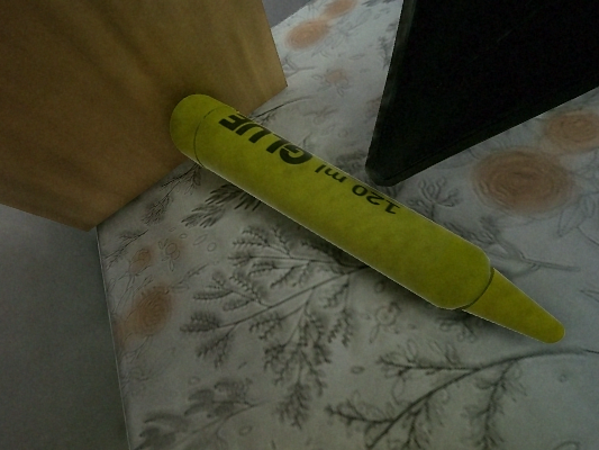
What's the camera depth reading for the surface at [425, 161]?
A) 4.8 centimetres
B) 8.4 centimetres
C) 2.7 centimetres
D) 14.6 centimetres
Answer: B
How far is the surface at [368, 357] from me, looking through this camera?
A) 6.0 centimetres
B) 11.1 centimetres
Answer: B
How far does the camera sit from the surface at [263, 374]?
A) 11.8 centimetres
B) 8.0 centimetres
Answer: A
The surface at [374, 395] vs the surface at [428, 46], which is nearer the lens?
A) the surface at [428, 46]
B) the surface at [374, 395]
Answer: A
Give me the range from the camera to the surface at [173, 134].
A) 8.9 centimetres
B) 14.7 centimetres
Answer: B
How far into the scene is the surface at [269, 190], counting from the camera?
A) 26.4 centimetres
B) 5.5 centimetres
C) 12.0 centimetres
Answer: C
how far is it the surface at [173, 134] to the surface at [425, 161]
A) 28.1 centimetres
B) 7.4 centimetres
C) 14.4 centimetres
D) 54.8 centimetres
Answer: C
